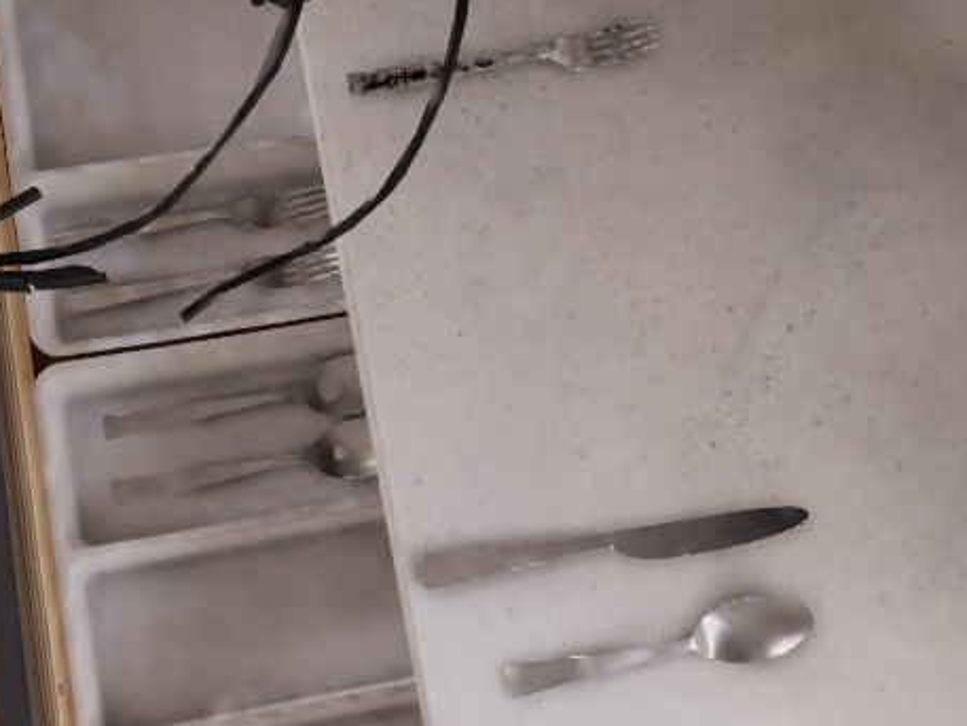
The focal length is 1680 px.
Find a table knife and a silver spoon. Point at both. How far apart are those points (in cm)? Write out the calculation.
Table knife: at (756, 521), depth ≈ 97.4 cm
Silver spoon: at (750, 633), depth ≈ 95.5 cm
Difference in the image plane ≈ 6.1 cm
Depth difference = 97.4 − 95.5 = 1.9 cm
Total distance = √(difference in the image plane² + depth difference²) = √(6.1² + 1.9²) = 6.4 cm
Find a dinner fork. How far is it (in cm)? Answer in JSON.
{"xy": [85, 303], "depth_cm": 113.1}
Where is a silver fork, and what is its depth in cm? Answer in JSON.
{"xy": [572, 45], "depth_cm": 105.1}
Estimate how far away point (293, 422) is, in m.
1.13
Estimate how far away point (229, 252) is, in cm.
115.8
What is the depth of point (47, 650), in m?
0.98
